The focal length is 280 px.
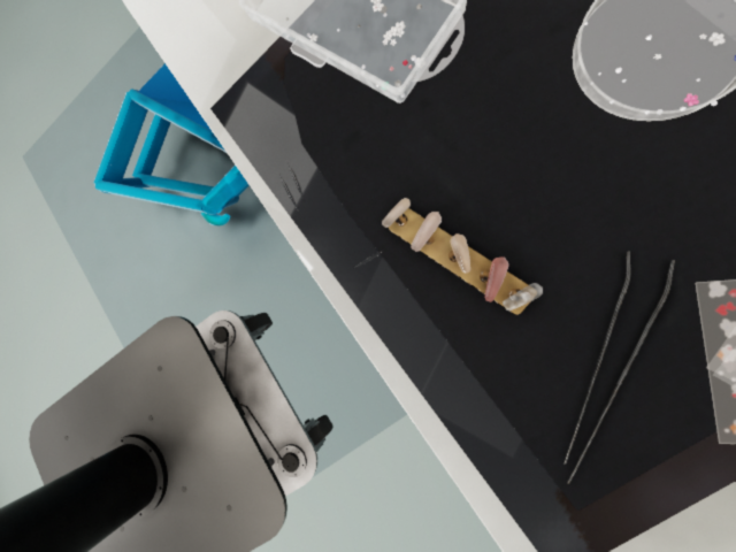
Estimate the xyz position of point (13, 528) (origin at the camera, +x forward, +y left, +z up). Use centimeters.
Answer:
(45.4, 58.3, -41.5)

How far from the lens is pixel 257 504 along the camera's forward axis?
613mm

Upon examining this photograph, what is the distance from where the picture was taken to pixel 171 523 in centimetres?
65.8

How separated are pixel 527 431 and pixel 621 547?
3.40 inches

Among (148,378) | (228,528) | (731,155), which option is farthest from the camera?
(148,378)

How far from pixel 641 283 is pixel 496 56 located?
18.9cm

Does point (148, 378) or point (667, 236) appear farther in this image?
point (148, 378)

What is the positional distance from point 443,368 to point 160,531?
0.903 m

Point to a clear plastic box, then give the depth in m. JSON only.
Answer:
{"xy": [347, 43], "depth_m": 0.230}

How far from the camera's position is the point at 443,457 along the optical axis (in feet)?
0.666

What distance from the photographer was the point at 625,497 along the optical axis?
17.8 cm

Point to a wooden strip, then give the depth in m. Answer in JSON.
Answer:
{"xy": [431, 243], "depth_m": 0.205}

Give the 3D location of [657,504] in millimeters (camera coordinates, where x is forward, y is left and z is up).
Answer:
(174, -183, -144)

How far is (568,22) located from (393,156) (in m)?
0.151

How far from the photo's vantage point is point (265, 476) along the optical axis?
2.008 feet

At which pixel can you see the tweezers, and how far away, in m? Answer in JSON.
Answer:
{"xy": [666, 293], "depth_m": 0.174}

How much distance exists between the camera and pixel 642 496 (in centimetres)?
17.6

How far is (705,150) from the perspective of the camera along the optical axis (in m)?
0.177

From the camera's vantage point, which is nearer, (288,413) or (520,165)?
(520,165)

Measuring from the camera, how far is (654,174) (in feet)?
0.597
